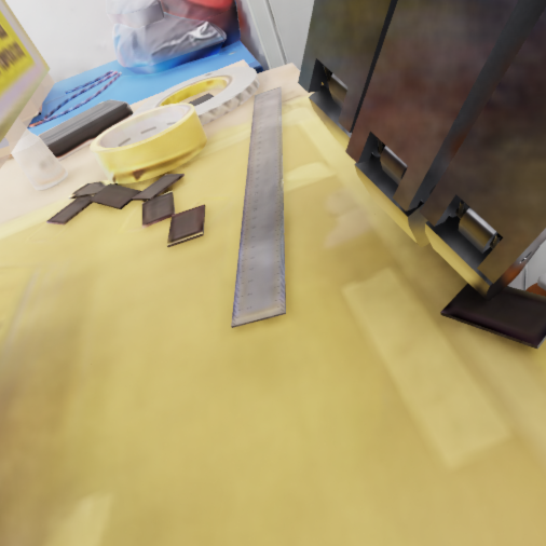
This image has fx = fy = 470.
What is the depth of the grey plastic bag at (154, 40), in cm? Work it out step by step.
True span ≈ 10.0 cm
Edge pixels: (138, 74), (168, 13)
Span in the image = √((168 − 138)² + (74 − 13)²) = 68 px
Depth = focal length × true span / span in the image = 470 × 10.0 / 68 = 69.1 cm
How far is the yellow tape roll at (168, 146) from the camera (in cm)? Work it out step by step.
True span ≈ 8.6 cm
Edge pixels: (99, 165), (200, 122)
Span in the image = √((200 − 99)² + (165 − 122)²) = 110 px
Depth = focal length × true span / span in the image = 470 × 8.6 / 110 = 36.7 cm
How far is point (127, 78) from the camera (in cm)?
72.1
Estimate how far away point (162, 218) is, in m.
0.31
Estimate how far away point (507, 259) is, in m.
0.13
